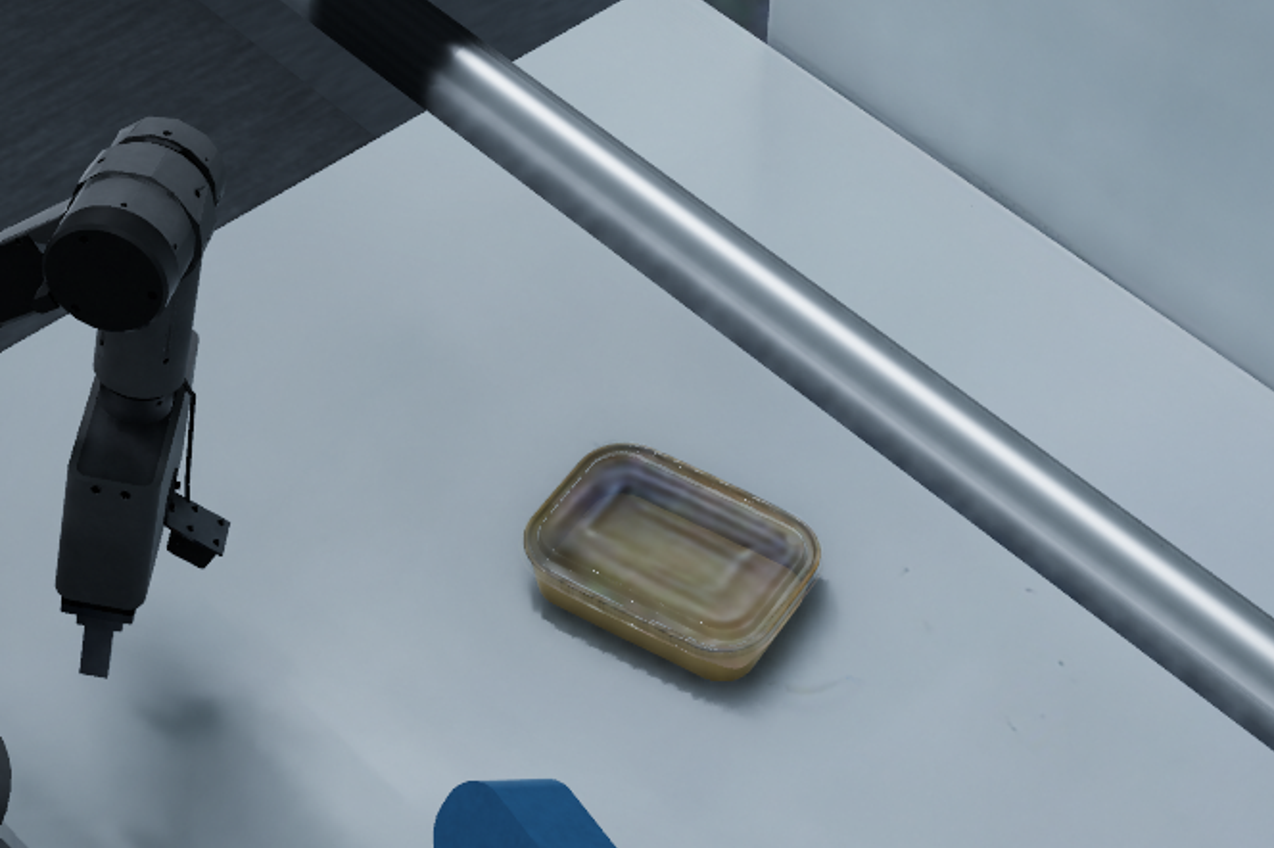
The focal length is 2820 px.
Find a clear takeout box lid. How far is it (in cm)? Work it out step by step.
Pixel: (666, 547)
Edge pixels: (550, 491), (795, 609)
Size in the image = √((795 − 550)² + (609 − 491)²) = 272 px
Real size ≈ 16.9 cm
Distance = focal length × real size ÷ size in the image = 2820 × 16.9 ÷ 272 = 175.2 cm
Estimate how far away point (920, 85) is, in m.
1.95
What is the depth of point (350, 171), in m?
1.94
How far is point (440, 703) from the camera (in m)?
1.64
